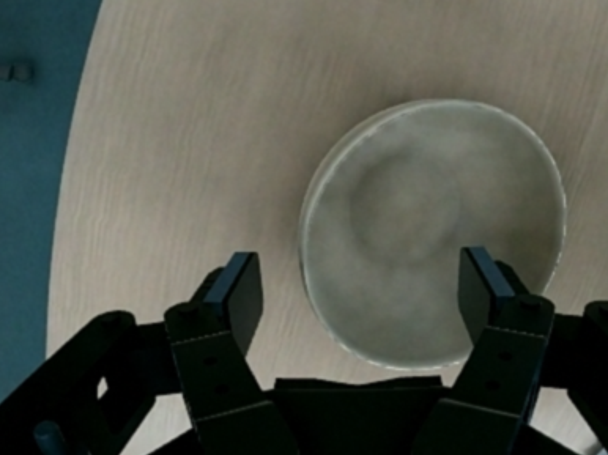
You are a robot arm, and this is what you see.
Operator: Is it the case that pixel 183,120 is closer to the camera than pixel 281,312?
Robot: yes
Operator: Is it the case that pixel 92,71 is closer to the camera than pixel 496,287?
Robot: no
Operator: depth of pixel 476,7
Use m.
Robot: 0.182 m, roughly.
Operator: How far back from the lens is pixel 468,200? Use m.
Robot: That's 0.199 m.
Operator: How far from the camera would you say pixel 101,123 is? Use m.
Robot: 0.180 m, roughly.
